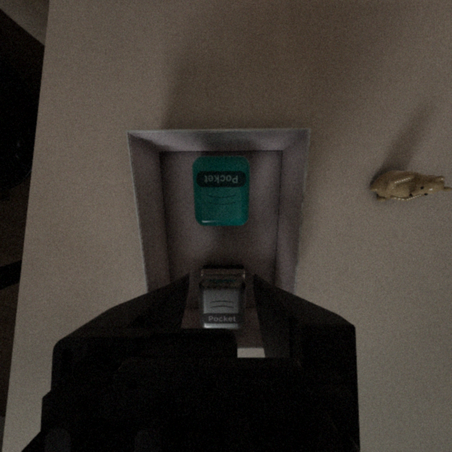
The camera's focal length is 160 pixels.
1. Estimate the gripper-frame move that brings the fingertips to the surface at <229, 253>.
0.3 inches to the right; 0.8 inches up; 0.9 inches forward.
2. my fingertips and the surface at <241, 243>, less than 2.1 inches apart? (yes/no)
Yes.
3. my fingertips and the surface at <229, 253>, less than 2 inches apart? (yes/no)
Yes.
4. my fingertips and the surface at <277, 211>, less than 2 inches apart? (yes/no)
No.
